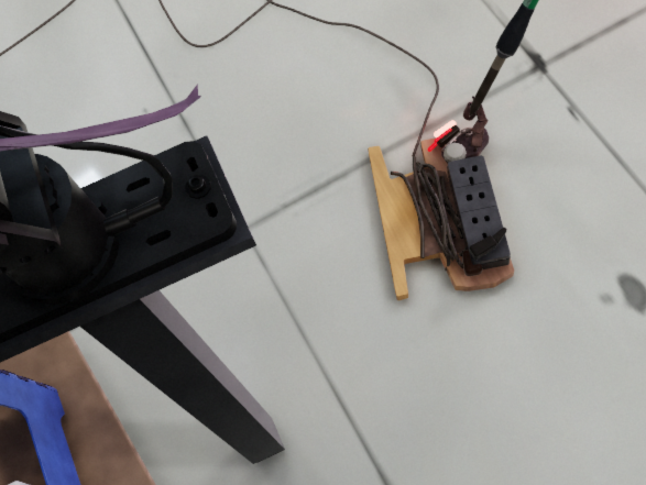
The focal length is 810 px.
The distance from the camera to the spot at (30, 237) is 38.8cm.
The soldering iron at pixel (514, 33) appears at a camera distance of 99.7cm.
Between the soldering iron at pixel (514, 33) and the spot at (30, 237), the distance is 75.9cm.
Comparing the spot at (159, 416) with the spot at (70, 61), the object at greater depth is the spot at (70, 61).
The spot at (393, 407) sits 100.6cm from the camera.
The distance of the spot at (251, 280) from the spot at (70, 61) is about 50.8cm.
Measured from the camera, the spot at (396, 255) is 107.2cm away.
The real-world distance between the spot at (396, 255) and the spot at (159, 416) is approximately 37.2cm.
